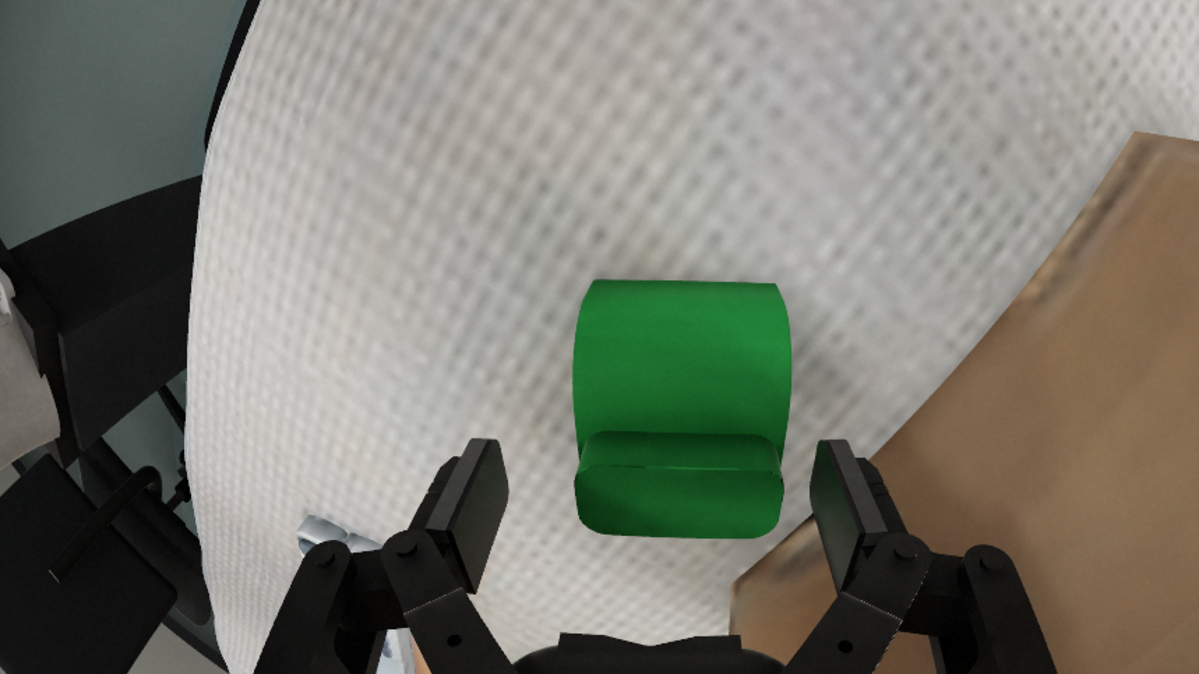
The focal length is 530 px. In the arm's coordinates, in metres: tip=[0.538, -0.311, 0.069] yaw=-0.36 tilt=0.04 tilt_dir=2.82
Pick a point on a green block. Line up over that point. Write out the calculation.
Green block: at (698, 420)
Going straight down, the gripper lands at: (659, 434)
Error right in the image: about 0.011 m
Error up in the image: about 0.005 m
Image right, in the arm's axes = (cos(yaw), sin(yaw)) = (cos(-0.36), sin(-0.36)) = (0.936, -0.352)
Image up, in the arm's axes = (-sin(yaw), cos(yaw)) = (0.352, 0.936)
Move = error right * image right + error up * image up = 0.011 * (0.936, -0.352) + 0.005 * (0.352, 0.936) = (0.012, 0.001) m
New position = tip + move = (0.538, -0.311) + (0.012, 0.001) = (0.550, -0.310) m
Distance to move = sqrt(0.012^2 + 0.001^2) = 0.012 m
Lined up before the move (within 0.02 m)? 0.012 < 0.02, so yes
